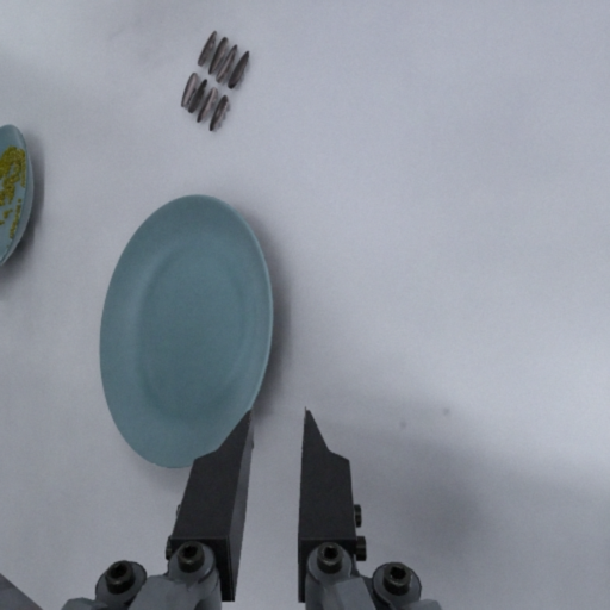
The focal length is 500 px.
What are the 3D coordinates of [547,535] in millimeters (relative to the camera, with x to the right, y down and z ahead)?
(99, 94, 204)

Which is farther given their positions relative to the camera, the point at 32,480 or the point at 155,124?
the point at 32,480

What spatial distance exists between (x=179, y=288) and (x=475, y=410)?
0.750ft

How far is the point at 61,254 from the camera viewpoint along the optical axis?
503 millimetres

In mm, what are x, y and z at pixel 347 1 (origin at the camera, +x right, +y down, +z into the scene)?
(26, -187, 307)

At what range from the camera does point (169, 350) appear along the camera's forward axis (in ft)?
1.20

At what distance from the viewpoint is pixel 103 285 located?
0.45 meters

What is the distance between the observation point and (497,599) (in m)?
0.21

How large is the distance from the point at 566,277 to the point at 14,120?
66.8 centimetres

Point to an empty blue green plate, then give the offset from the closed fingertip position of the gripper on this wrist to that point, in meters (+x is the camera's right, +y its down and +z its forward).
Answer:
[218,336], offset (-0.049, -0.014, 0.169)

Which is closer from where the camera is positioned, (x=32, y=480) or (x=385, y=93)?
(x=385, y=93)

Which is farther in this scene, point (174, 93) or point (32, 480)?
point (32, 480)

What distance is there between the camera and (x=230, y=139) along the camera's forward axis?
360mm

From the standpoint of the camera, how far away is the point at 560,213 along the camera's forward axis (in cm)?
21.6

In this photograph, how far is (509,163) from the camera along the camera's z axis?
0.23 metres

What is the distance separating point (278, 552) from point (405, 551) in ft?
0.27

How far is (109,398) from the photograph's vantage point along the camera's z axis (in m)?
0.38

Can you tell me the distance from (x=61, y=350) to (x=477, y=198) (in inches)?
16.04
